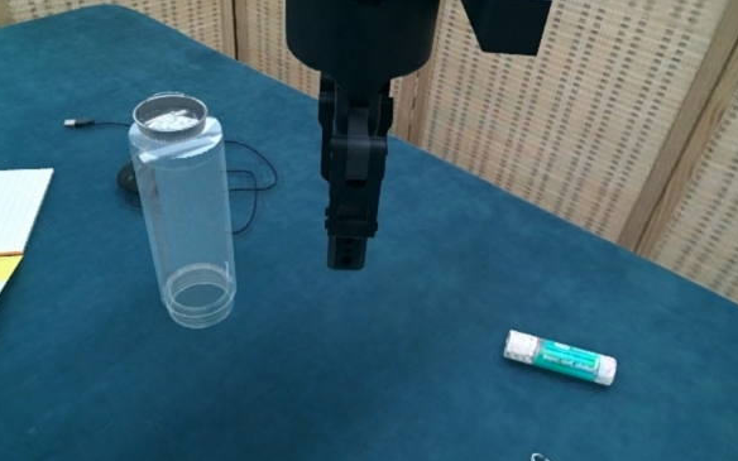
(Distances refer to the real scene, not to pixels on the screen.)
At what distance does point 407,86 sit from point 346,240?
2.941 ft

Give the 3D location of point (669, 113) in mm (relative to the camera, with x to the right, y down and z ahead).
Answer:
(450, -176, 884)

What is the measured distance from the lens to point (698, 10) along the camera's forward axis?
31.49 inches

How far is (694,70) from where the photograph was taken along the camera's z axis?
83.6cm

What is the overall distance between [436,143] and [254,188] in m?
0.586

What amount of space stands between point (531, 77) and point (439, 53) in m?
0.187

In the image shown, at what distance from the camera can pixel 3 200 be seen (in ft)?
2.121

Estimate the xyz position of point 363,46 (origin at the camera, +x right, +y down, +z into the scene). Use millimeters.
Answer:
(-3, -83, 268)

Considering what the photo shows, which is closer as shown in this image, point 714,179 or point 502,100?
point 714,179

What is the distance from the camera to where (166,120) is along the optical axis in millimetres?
447

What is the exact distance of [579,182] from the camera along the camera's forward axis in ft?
3.394

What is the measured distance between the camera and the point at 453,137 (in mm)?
1167

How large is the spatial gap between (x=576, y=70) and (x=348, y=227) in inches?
30.43

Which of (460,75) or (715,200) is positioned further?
(460,75)

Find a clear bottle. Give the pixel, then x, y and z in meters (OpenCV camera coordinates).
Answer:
(187, 222), at (-0.138, -0.006, 0.456)

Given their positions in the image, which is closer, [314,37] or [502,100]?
[314,37]

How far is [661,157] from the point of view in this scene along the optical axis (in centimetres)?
91.9

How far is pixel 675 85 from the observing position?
86.1 centimetres
